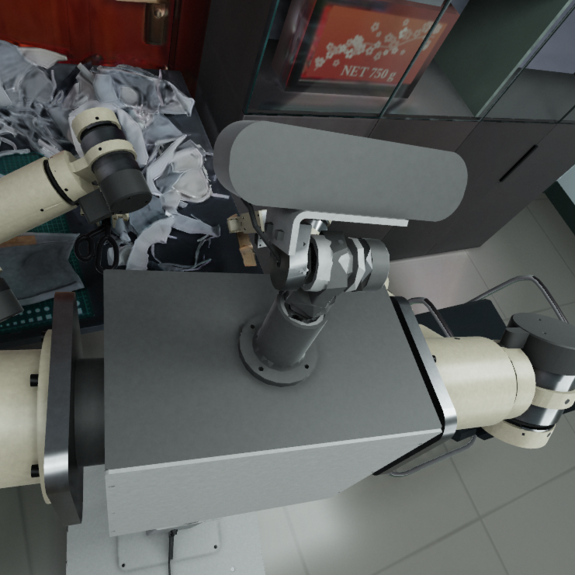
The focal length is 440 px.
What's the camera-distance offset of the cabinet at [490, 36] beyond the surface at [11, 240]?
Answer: About 36.6 cm
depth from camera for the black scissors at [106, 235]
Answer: About 85.8 cm
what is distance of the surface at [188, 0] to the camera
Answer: About 125.9 cm
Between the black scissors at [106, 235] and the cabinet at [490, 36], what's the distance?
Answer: About 115.8 cm
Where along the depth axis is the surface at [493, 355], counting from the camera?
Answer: About 53.4 cm
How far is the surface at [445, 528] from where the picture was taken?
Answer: About 168.4 cm
